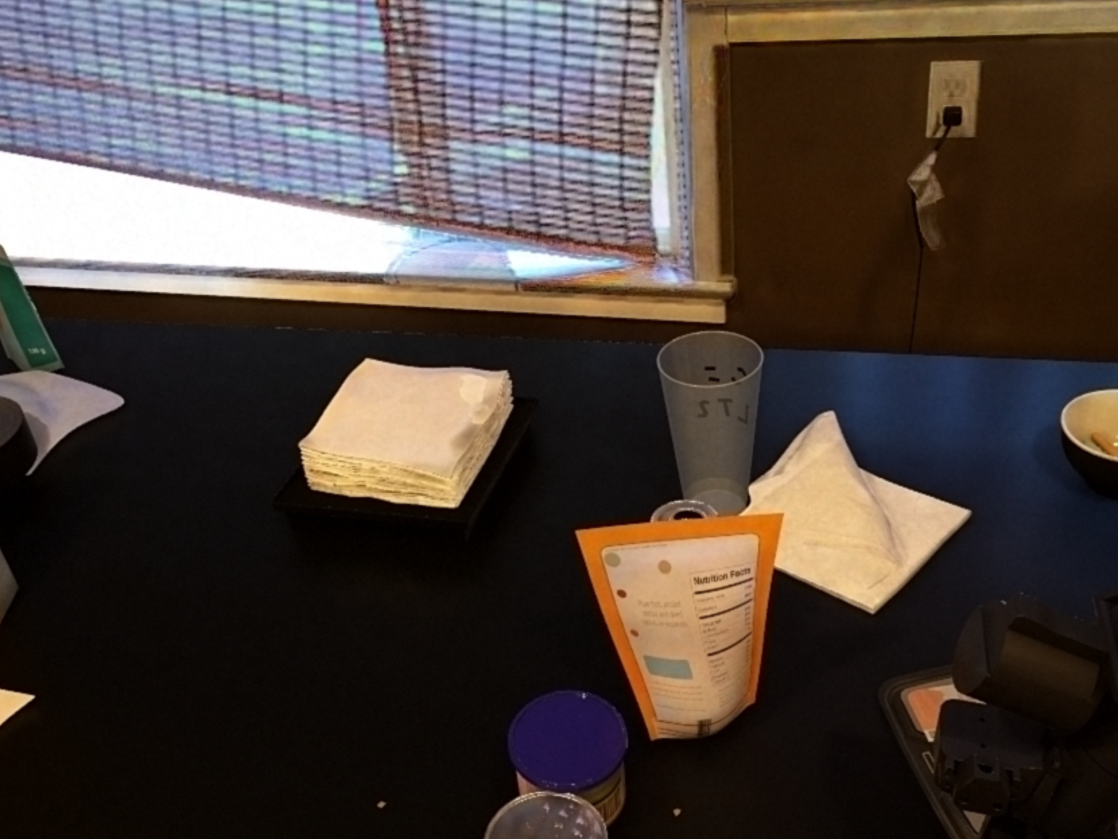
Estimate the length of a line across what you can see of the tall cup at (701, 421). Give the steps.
Real span ≈ 7.8 cm
Edge pixels: (668, 418), (755, 427)
Apparent span = √((755 − 668)² + (427 − 418)²) = 87 px
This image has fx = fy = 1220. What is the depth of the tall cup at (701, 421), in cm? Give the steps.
Distance = focal length × real span ÷ apparent span = 1220 × 7.8 ÷ 87 = 109.4 cm
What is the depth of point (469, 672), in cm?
104.1
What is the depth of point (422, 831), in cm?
91.1
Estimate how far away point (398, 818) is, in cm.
92.4
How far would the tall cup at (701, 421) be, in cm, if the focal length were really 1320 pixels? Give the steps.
Distance = focal length × real span ÷ apparent span = 1320 × 7.8 ÷ 87 = 118.3 cm
